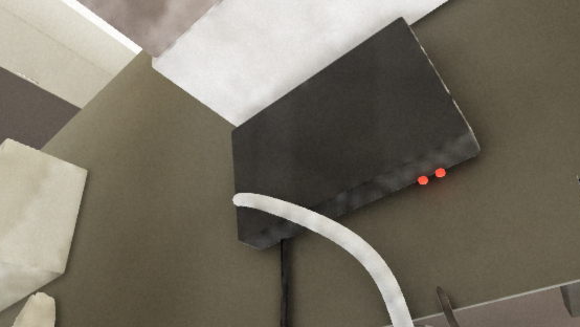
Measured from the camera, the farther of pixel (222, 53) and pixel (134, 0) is pixel (222, 53).
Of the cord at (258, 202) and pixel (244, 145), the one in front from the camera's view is the cord at (258, 202).
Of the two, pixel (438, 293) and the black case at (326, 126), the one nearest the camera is pixel (438, 293).
